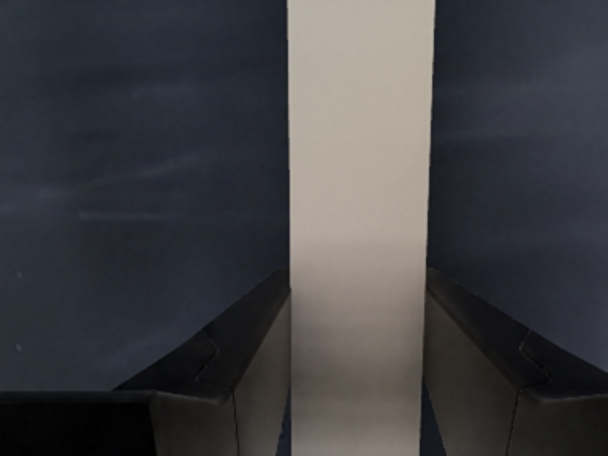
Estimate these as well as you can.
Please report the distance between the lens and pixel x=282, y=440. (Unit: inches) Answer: I'd estimate 6.1 in.
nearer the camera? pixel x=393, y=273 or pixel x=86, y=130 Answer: Going with pixel x=393, y=273.
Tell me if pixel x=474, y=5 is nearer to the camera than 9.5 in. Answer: yes
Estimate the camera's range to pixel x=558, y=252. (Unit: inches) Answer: The depth is 4.6 in.
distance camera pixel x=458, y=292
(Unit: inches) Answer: Somewhere near 3.9 in.
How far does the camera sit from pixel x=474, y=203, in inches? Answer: It's about 4.8 in away.
